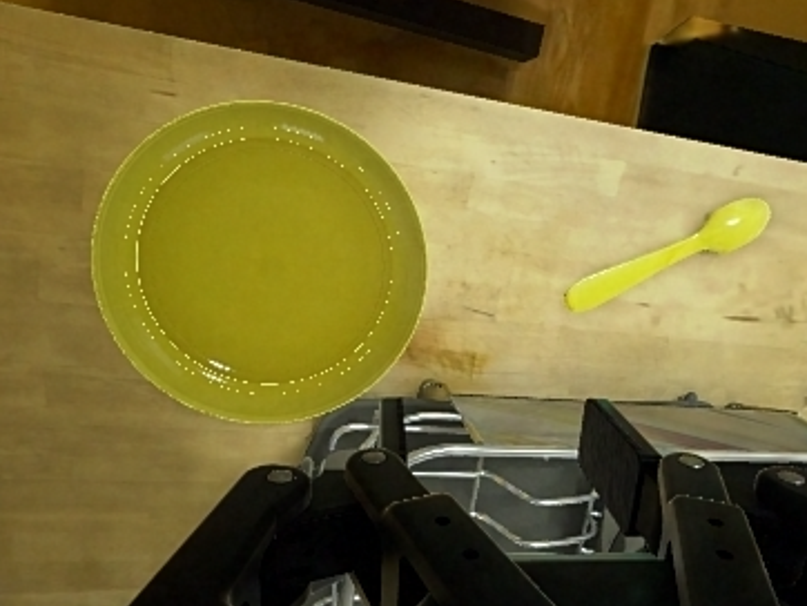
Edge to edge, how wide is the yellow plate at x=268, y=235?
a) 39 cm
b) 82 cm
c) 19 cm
c
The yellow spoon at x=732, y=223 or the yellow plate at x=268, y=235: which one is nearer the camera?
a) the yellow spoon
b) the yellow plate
b
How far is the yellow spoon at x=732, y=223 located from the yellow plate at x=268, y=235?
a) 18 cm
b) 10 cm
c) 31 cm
c
